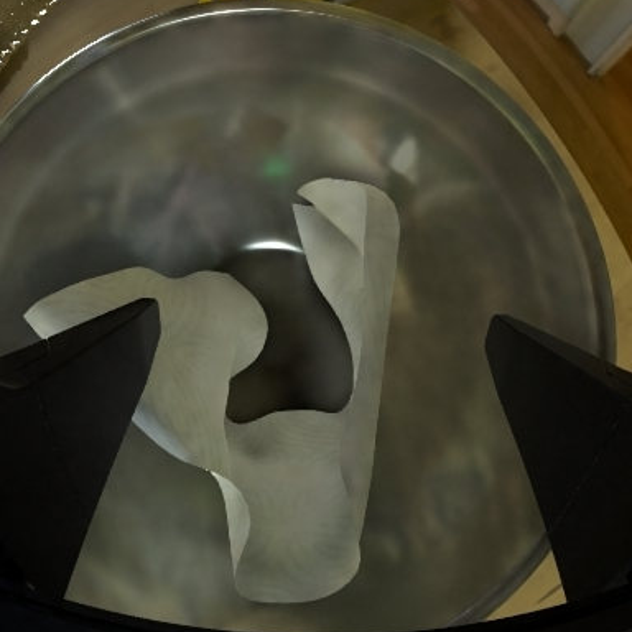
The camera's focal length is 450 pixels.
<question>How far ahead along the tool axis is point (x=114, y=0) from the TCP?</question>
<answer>21.3 centimeters.</answer>
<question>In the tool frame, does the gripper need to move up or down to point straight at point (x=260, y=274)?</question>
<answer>Down.</answer>
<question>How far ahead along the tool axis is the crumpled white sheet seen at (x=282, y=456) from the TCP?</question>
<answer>4.0 centimeters.</answer>
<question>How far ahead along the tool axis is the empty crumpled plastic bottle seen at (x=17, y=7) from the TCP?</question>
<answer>16.7 centimeters.</answer>
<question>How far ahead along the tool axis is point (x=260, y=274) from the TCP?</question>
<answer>11.1 centimeters.</answer>
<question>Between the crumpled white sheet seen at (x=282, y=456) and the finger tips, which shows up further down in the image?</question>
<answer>The crumpled white sheet seen at (x=282, y=456).</answer>
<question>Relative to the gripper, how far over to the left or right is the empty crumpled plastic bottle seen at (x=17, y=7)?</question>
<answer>19.3 centimeters left.</answer>
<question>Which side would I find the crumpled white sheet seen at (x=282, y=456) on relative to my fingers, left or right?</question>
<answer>Left.</answer>
